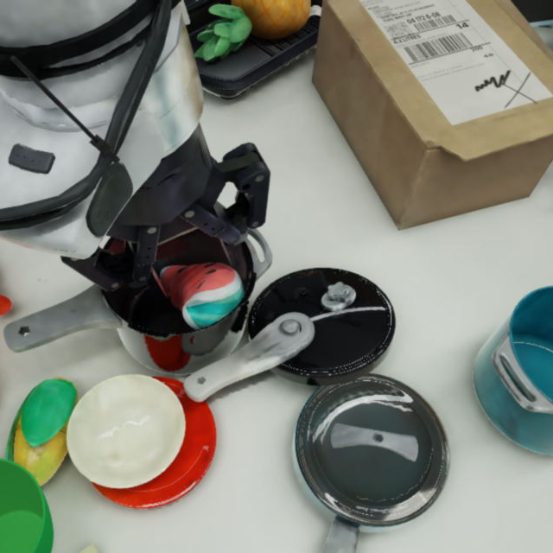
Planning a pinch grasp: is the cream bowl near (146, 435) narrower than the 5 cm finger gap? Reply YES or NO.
NO

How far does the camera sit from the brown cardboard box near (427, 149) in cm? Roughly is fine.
About 48 cm

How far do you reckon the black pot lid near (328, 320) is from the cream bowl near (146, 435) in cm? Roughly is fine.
About 17 cm

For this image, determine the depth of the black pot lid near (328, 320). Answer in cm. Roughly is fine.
About 47 cm

